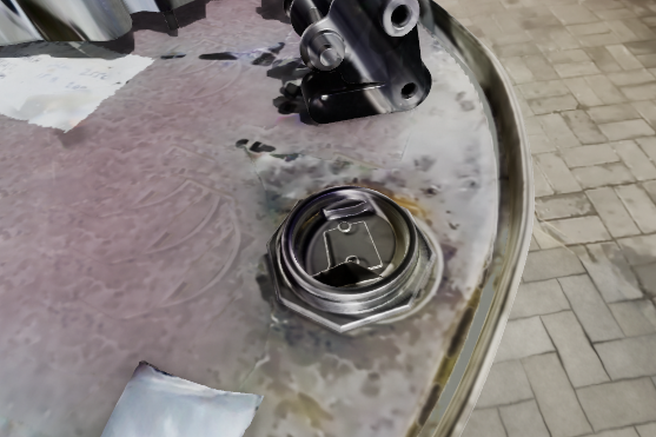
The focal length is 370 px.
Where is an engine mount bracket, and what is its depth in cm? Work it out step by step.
Pixel: (368, 24)
Opposite edges: (300, 53), (417, 32)
Apparent size = √((417 - 300)² + (53 - 32)²) = 119 px
True size ≈ 6.4 cm
Distance = focal length · true size / apparent size = 370 · 6.4 / 119 = 19.9 cm
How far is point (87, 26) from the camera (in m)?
0.252
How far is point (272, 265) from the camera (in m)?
0.174
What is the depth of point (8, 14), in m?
0.253
